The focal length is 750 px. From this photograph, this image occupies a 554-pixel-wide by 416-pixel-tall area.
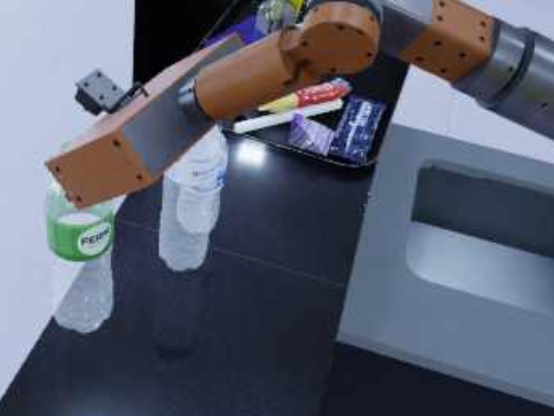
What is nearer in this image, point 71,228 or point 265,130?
point 71,228

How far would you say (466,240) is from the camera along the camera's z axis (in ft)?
5.706

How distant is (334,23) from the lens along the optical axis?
0.425 metres

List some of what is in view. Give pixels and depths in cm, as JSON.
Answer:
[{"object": "dark blue snack packet", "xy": [368, 111], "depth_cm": 121.0}, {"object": "purple triangular packet", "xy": [302, 132], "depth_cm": 111.8}, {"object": "long white rod", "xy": [256, 119], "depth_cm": 113.8}]

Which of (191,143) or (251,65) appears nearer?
(251,65)

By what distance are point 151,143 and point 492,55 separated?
0.221 metres

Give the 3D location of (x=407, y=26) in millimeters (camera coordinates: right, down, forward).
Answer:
(78, -110, 461)

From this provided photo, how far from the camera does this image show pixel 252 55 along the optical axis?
1.539 feet

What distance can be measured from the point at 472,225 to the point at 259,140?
0.771 meters

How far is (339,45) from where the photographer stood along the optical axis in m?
0.441

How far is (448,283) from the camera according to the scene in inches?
64.13

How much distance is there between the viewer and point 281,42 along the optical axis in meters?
0.456

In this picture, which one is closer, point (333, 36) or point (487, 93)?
point (333, 36)

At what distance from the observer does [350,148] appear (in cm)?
113.7

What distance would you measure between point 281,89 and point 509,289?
1.295m

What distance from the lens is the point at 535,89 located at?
479mm

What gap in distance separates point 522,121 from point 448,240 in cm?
125.5

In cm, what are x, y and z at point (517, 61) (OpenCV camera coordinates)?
(14.7, -9.0, 47.5)
